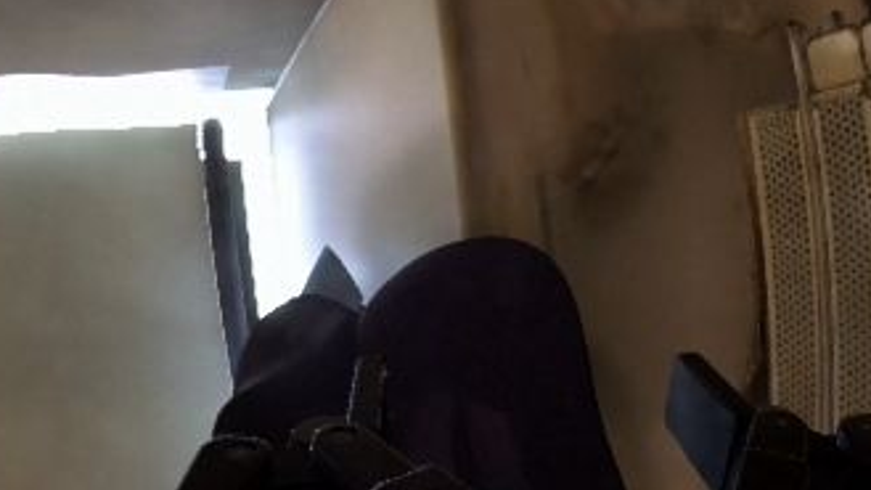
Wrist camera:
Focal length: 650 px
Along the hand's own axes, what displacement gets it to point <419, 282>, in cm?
2.9 to the left, 0.6 up, 6.8 forward
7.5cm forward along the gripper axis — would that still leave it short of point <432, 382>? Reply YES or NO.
NO.
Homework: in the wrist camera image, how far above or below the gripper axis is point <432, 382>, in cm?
1.9 down
